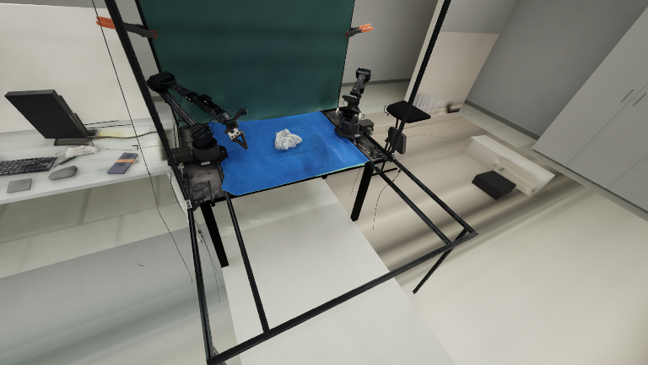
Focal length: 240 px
viewer distance to the flat case at pixel x=118, y=168 = 4 ft
further back: the black block at pixel x=482, y=180 or the mouse at pixel x=55, y=175 = The black block
camera range to the white towel at pixel x=283, y=143 = 5 ft
the point at x=465, y=240 vs the screen at pixel x=57, y=126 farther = The screen at pixel x=57, y=126
the thin grey slab at pixel x=16, y=187 depth estimate = 4 ft
